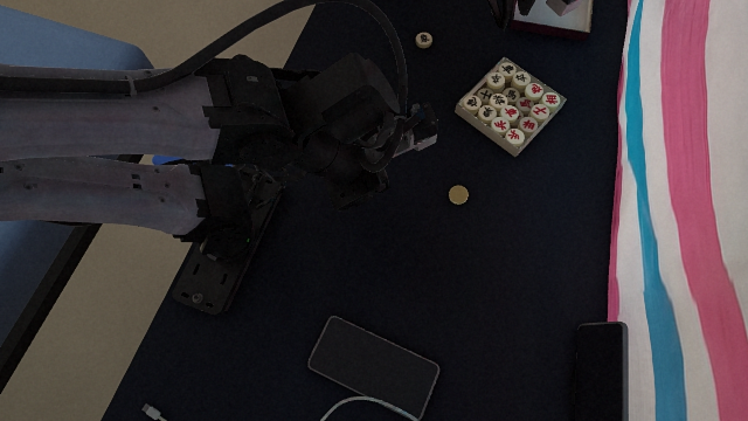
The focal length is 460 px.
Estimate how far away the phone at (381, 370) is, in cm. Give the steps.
Real size ≈ 15.3 cm
Edge pixels: (317, 340), (431, 394)
Size in the image = √((431 - 317)² + (394 - 340)²) = 126 px
Distance from the camera = focal length · real size / size in the image = 460 · 15.3 / 126 = 55.9 cm
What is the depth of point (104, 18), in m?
1.754
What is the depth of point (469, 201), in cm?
65.8
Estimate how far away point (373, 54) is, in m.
0.754
